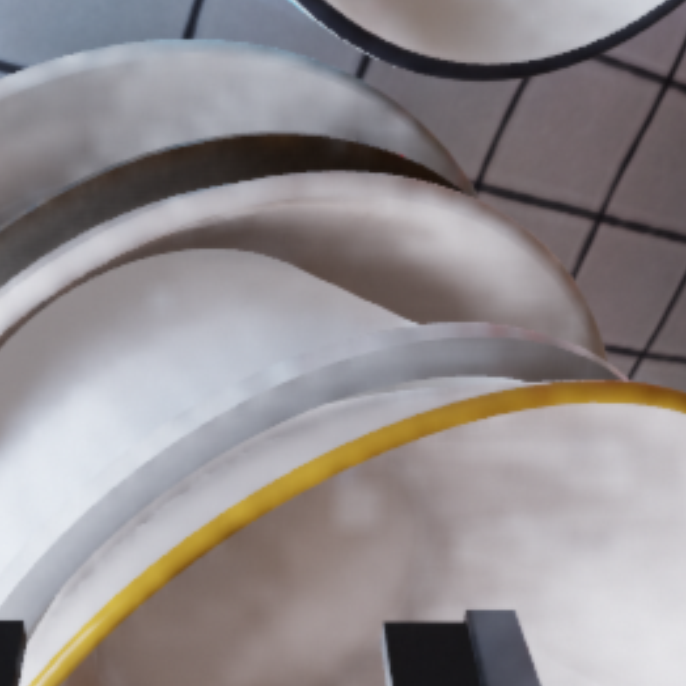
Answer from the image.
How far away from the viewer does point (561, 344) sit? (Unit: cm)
Maybe 17.0 cm.
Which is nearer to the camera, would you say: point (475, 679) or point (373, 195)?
It's point (475, 679).
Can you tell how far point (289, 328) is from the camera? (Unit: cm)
It's 17.6 cm away.
